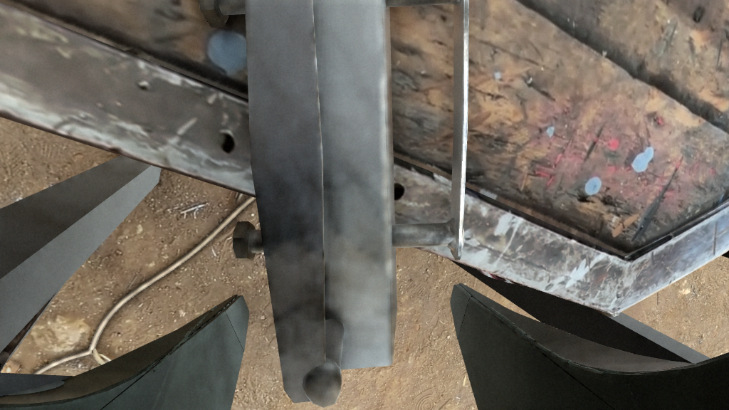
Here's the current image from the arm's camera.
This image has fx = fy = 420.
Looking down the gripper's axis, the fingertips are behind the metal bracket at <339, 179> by 0.9 cm.
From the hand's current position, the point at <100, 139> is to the left.
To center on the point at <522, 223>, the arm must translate right.
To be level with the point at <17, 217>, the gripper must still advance 15.0 cm.
